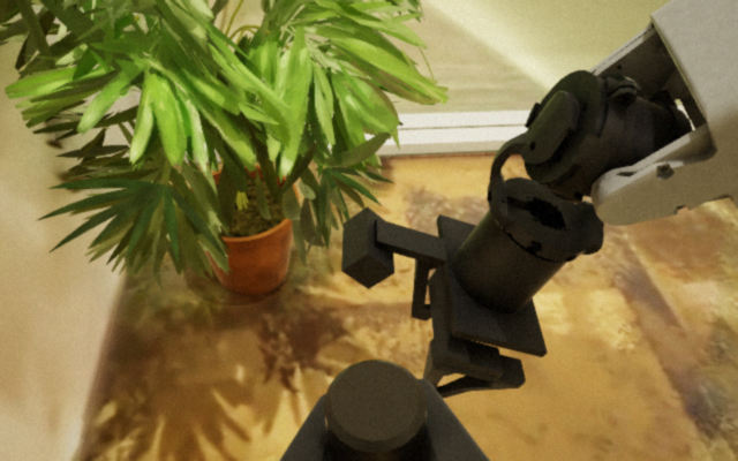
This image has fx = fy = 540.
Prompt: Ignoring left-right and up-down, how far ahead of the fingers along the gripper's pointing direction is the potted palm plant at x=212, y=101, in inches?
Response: 15.5in

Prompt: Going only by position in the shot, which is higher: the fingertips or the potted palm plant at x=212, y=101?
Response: the potted palm plant at x=212, y=101

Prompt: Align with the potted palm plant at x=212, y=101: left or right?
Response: left

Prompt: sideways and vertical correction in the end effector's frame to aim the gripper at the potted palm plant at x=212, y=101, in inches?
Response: 5.2in left, 1.1in down

